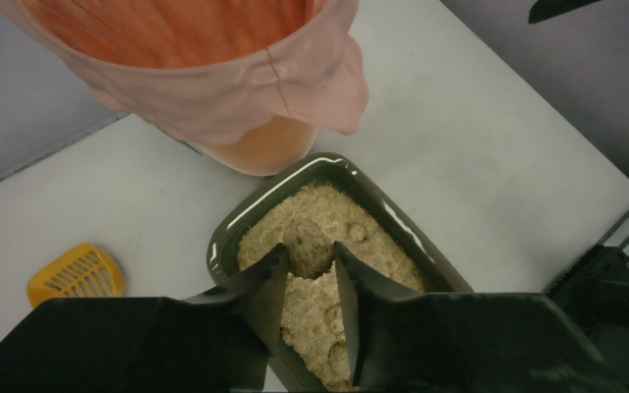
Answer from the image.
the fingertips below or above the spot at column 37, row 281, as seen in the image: above
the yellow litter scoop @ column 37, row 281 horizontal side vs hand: left
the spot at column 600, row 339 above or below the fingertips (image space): below
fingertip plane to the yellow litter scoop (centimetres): 5.0
